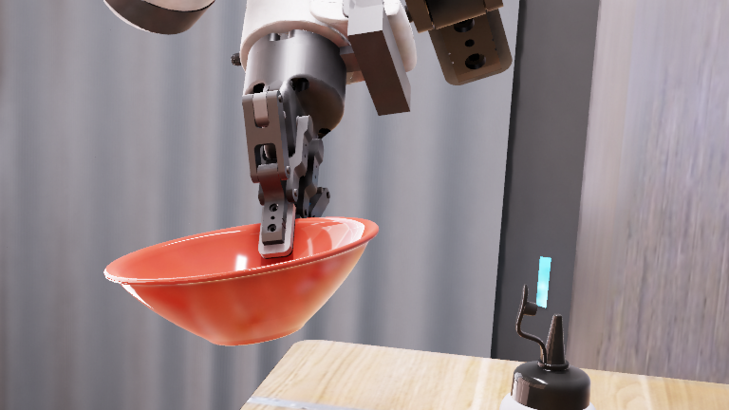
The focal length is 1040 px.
Give me the depth of the surface at (x=702, y=82).
=> 2.24 meters.
Let me know the depth of the red bowl near (x=231, y=305).
=> 0.56 meters.
What's the camera's distance to the surface at (x=546, y=146)?
=> 2.31 meters.
I'd like to know the distance between the surface at (x=492, y=257) and the red bowl near (x=231, y=305).
=> 1.79 meters.
